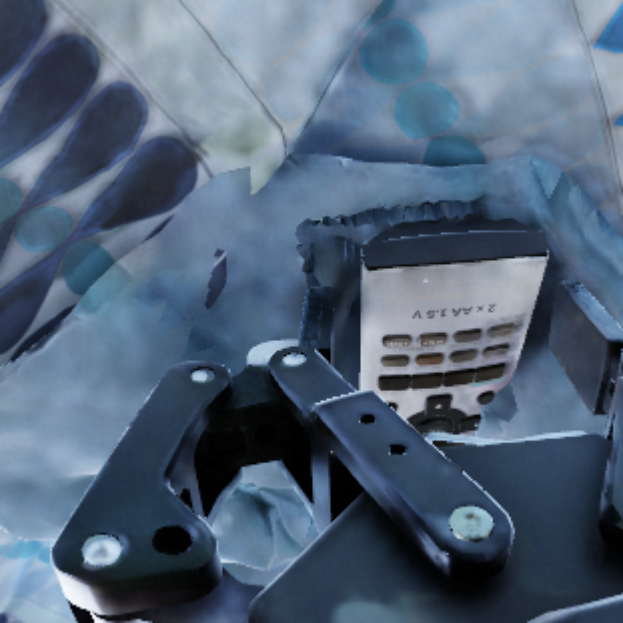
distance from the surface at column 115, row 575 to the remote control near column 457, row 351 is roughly 4.9 inches
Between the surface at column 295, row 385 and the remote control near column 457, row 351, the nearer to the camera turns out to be the surface at column 295, row 385.
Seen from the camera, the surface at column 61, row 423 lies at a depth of 6.7 inches.
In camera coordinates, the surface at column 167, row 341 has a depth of 6.6 inches.
